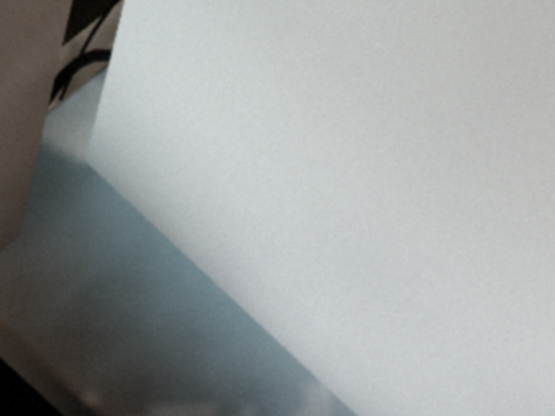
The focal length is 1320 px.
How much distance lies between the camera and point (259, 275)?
0.491 m

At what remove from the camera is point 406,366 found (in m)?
0.458

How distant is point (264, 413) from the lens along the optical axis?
1.650ft

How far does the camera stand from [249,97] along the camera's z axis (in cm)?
41.3

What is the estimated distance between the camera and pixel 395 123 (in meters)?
0.369

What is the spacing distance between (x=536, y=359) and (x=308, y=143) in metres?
0.096

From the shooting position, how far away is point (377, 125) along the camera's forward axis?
0.375 meters

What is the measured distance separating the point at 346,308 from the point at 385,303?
0.025 metres

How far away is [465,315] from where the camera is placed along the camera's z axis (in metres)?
0.410

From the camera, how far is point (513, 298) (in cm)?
38.6

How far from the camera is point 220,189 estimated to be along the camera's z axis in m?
0.467

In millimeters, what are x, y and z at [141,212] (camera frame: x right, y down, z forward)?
(-54, 2, 525)

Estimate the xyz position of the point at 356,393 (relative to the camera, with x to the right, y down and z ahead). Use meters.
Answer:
(0.030, 0.071, 0.501)

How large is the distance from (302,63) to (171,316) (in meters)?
0.162

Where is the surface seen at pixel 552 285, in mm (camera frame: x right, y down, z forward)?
(78, 22, 368)
